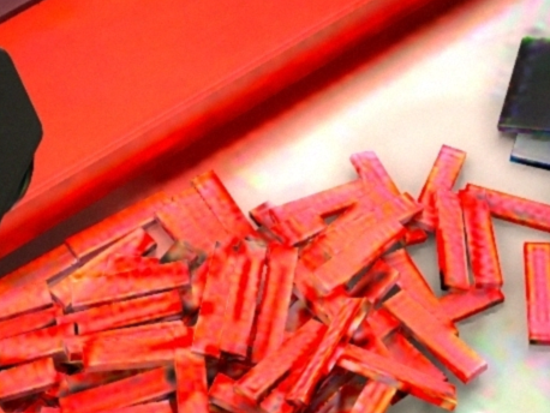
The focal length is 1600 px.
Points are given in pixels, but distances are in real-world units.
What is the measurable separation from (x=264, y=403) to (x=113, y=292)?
0.051 metres

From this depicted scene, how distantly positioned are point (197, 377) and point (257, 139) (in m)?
0.088

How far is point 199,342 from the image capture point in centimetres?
36.6

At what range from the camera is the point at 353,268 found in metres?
0.383

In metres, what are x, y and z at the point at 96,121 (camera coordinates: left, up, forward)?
(0.045, 0.021, 0.400)

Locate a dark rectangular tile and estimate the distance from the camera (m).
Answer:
(545, 61), 0.432 m

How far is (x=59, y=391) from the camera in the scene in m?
0.371

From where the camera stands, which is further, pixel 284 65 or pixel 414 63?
pixel 414 63

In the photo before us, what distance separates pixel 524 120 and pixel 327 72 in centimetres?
5.7

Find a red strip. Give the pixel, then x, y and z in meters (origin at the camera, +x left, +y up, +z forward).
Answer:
[464, 354], at (-0.044, -0.035, 0.373)

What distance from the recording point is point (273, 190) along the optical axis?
41.8 cm

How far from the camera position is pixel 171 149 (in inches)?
16.07

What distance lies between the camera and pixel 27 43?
1.381 ft

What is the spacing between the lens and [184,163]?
1.390ft

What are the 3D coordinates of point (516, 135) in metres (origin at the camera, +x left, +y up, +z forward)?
(-0.064, 0.019, 0.426)

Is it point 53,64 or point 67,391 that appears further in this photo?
point 53,64

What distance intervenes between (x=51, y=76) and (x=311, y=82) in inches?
2.92

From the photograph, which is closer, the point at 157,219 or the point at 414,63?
the point at 157,219

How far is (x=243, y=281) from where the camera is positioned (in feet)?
1.230
